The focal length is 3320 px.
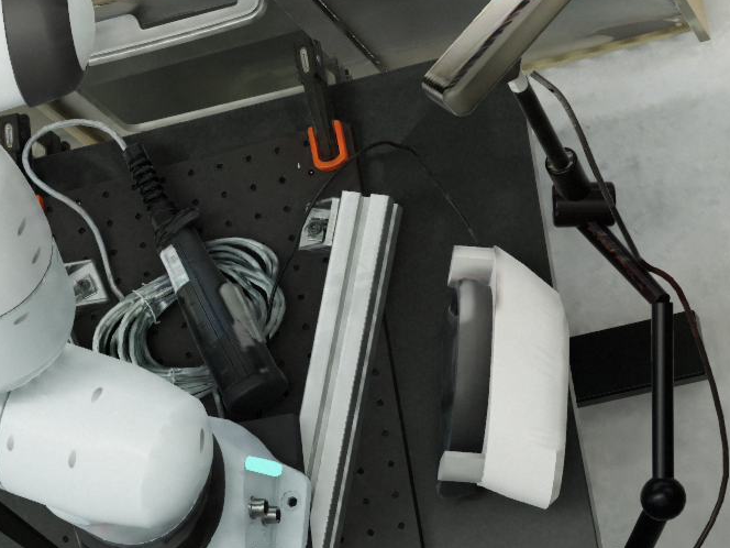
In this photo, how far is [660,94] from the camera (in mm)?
3386

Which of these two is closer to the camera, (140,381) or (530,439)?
(140,381)

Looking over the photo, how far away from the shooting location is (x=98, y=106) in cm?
332.8

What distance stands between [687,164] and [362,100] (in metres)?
0.731

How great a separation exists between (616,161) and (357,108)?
72.5cm

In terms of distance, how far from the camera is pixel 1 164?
6.716 feet

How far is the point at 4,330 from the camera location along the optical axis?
2.103m

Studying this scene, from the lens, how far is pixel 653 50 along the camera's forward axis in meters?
3.400

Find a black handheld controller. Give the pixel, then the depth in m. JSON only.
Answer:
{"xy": [235, 365], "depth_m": 2.609}

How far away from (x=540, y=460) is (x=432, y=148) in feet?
1.103

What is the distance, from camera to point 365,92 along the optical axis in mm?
2708

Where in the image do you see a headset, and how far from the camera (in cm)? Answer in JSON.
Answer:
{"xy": [522, 388], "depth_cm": 245.3}

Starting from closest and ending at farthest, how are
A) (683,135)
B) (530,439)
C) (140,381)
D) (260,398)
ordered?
(140,381)
(530,439)
(260,398)
(683,135)

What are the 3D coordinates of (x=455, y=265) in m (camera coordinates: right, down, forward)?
(0.069, -0.006, 2.528)

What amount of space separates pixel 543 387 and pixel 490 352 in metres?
0.048

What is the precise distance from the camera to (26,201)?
2.072 meters

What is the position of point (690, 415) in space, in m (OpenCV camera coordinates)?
(0.323, 0.140, 3.295)

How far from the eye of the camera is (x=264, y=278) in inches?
104.80

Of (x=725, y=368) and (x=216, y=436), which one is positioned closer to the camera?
(x=216, y=436)

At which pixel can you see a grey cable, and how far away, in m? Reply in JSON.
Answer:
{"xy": [145, 302], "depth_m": 2.678}
